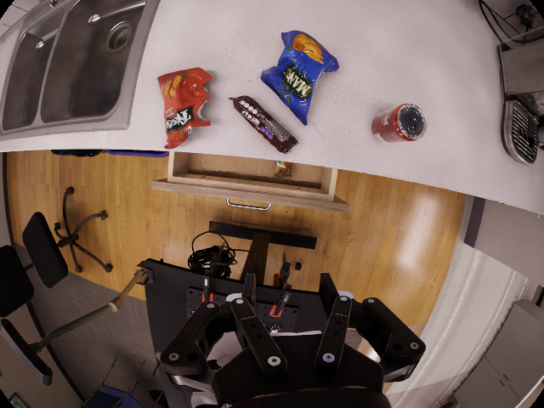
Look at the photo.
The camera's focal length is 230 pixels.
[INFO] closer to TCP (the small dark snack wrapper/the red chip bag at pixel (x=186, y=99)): the small dark snack wrapper
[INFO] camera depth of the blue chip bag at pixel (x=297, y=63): 29 centimeters
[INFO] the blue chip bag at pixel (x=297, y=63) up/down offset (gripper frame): up by 25 centimeters
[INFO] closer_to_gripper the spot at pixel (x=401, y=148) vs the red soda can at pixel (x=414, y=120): the red soda can
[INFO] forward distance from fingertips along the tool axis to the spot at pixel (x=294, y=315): 30 centimeters
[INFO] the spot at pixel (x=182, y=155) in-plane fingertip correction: left by 23 centimeters and up by 11 centimeters
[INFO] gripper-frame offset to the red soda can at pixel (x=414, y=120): right by 19 centimeters, up by 17 centimeters and forward by 12 centimeters
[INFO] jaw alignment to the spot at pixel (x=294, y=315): right by 5 centimeters and down by 30 centimeters
